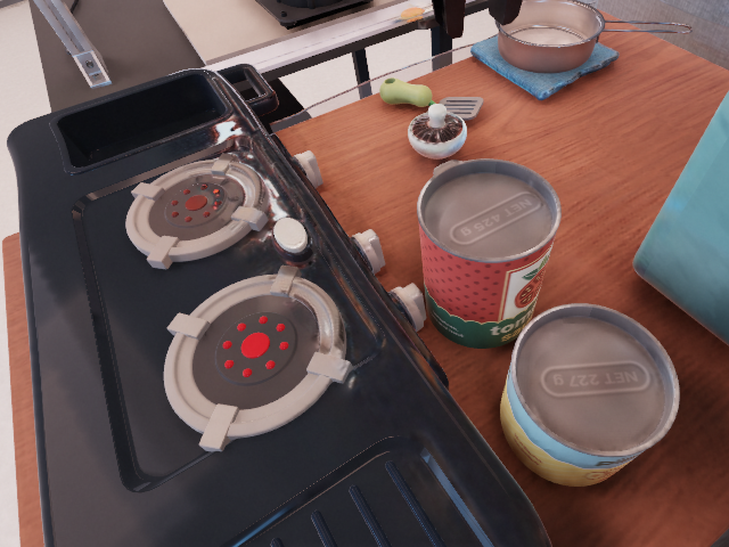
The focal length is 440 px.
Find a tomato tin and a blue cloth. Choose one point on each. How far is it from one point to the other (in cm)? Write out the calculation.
Tomato tin: pixel (496, 209), depth ≈ 20.8 cm
Blue cloth: pixel (597, 62), depth ≈ 40.2 cm
Difference in the image plane ≈ 20.5 cm
Depth difference = 40.2 − 20.8 = 19.4 cm
Distance = √(difference in the image plane² + depth difference²) = √(20.5² + 19.4²) = 28.2 cm
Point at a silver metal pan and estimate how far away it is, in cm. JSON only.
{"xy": [568, 33], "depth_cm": 43.2}
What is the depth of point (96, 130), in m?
0.339
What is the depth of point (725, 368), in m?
0.233
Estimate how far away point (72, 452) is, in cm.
17.8
